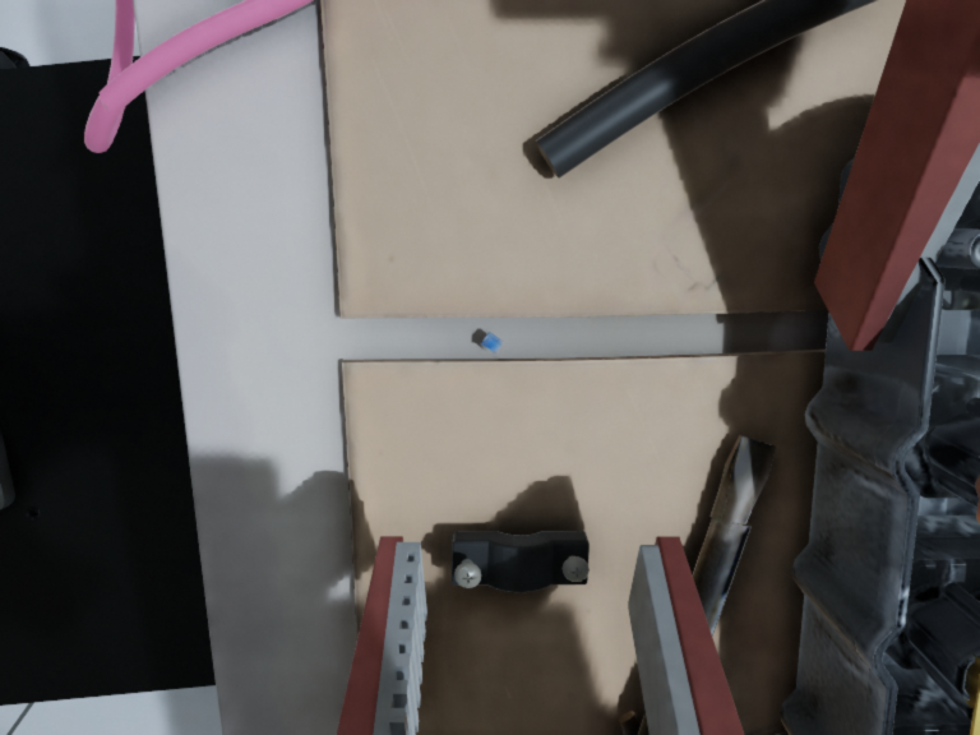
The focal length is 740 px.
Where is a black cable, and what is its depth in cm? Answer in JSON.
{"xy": [735, 50], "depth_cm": 13.1}
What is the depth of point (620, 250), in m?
0.144
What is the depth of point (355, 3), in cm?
13.6
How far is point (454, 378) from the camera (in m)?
0.149
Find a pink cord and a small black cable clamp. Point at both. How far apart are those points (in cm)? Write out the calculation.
Pink cord: pixel (123, 87), depth ≈ 13.3 cm
Small black cable clamp: pixel (503, 555), depth ≈ 14.3 cm
Difference in the image plane ≈ 11.1 cm
Depth difference = 14.3 − 13.3 = 1.0 cm
Straight-line distance = √(difference in the image plane² + depth difference²) = √(11.1² + 1.0²) = 11.1 cm
